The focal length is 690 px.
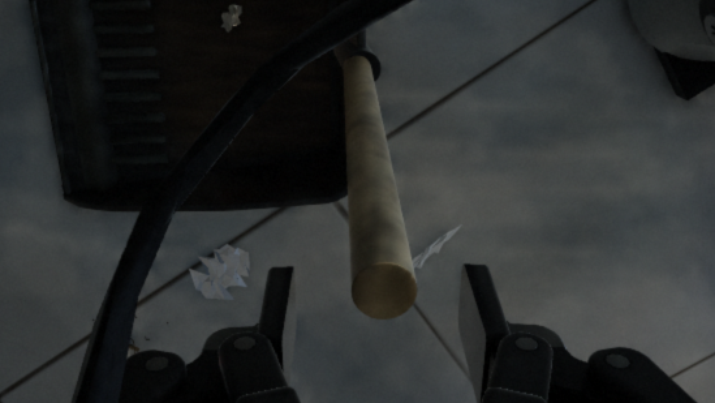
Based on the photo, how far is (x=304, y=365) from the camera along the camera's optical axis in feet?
2.280

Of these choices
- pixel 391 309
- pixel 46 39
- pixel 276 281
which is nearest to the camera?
pixel 276 281

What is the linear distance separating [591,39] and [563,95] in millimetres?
51

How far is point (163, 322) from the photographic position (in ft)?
2.177

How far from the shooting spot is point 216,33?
0.559m

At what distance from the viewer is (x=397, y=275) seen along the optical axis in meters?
0.203

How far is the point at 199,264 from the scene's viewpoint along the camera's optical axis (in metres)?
0.642

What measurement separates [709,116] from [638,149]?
6.7cm

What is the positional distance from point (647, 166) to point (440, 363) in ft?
0.914

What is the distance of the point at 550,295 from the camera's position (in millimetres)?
684

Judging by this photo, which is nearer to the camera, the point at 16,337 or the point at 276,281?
the point at 276,281

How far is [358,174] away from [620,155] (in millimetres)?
431

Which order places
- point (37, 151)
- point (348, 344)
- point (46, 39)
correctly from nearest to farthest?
point (46, 39) → point (37, 151) → point (348, 344)

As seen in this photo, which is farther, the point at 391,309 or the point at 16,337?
the point at 16,337

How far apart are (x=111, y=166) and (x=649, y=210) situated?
1.626ft

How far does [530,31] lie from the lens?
1.905 feet

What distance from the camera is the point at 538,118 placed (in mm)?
611

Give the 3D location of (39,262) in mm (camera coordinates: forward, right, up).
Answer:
(629, -293, -56)

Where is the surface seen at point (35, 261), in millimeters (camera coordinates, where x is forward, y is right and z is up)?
(629, -296, -55)

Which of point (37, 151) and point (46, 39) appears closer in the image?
point (46, 39)

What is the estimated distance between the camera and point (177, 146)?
0.593 metres

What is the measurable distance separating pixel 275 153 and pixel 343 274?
138 mm

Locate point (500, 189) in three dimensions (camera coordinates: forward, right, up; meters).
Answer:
(0.635, 0.132, 0.011)
